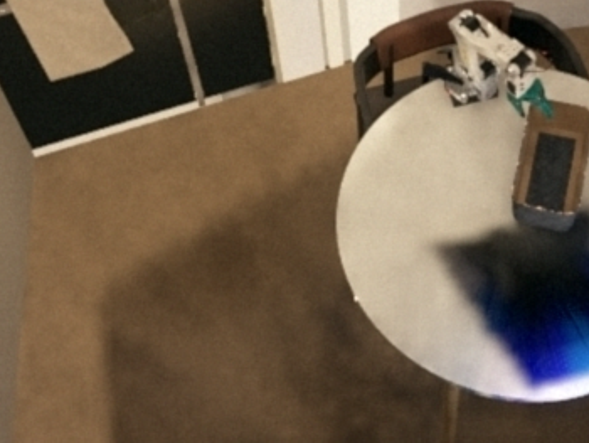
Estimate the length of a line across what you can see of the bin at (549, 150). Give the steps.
Physical span ≈ 26.4 cm
Edges: (539, 227), (564, 102)
Span in the image = √((564 - 539)² + (227 - 102)²) = 127 px
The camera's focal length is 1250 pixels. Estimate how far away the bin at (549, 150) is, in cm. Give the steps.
Distance = focal length · physical span / span in the image = 1250 · 26.4 / 127 = 259.8 cm
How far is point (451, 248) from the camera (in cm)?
248.4
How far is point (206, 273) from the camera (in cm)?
328.5
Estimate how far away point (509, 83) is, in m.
2.44
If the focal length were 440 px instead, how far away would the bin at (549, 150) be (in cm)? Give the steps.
Distance = focal length · physical span / span in the image = 440 · 26.4 / 127 = 91.5 cm
